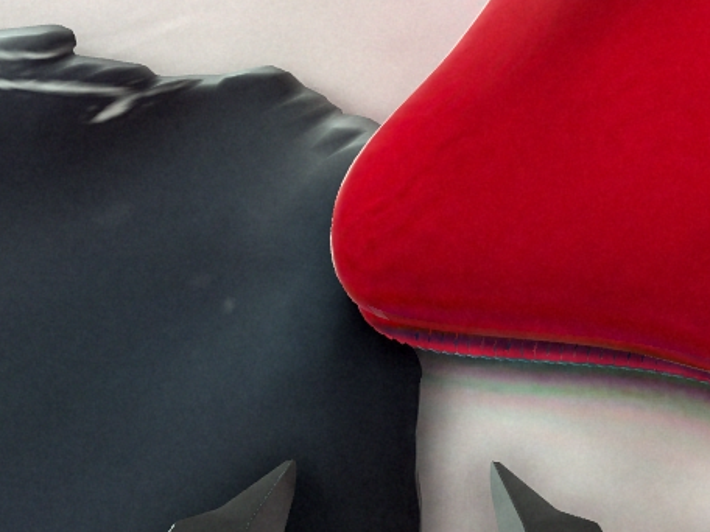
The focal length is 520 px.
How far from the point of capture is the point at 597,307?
10.5cm

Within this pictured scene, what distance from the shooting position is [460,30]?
23.4 cm

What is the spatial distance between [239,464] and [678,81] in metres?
0.129

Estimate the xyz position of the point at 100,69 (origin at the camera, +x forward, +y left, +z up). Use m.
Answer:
(0.212, 0.097, 0.076)

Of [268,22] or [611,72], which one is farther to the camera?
[268,22]

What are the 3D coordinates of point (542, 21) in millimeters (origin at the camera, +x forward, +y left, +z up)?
(123, -46, 60)

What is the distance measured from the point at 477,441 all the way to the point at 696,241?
70 mm

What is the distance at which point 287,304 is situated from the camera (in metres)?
0.148

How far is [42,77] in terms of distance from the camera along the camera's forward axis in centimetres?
21.0

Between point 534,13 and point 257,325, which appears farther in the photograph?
point 257,325

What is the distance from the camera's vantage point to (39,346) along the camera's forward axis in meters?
0.154

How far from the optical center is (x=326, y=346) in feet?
0.455

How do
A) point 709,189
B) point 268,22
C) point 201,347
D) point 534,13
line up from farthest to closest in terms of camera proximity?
point 268,22, point 201,347, point 534,13, point 709,189

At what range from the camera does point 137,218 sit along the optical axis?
0.176m

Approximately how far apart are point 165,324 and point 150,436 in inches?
1.28

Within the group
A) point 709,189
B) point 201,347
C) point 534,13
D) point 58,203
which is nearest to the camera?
point 709,189

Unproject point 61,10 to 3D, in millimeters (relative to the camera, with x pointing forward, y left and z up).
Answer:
(265, 139, 122)

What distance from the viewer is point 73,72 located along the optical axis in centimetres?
21.0

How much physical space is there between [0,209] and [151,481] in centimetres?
11.3

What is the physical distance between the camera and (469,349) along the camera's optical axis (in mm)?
132

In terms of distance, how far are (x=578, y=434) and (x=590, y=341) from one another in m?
0.032

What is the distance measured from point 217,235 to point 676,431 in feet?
0.468

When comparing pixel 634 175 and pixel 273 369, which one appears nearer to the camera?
pixel 634 175
